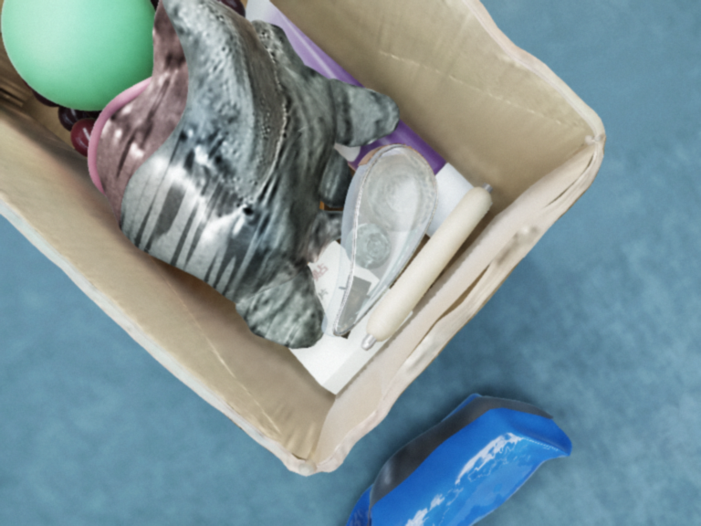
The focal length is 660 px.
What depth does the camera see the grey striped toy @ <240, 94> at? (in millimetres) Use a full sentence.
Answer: Measured from the camera, the grey striped toy @ <240, 94> is 228 millimetres away.
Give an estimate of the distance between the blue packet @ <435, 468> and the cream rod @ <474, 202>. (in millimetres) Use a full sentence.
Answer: The blue packet @ <435, 468> and the cream rod @ <474, 202> are 123 millimetres apart.
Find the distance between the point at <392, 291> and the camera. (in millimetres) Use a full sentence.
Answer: The image puts the point at <392, 291> at a depth of 281 millimetres.
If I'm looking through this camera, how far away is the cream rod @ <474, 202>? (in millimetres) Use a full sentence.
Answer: The camera depth at the cream rod @ <474, 202> is 295 millimetres.
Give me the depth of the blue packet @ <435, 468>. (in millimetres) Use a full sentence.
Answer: The distance from the camera to the blue packet @ <435, 468> is 304 millimetres.
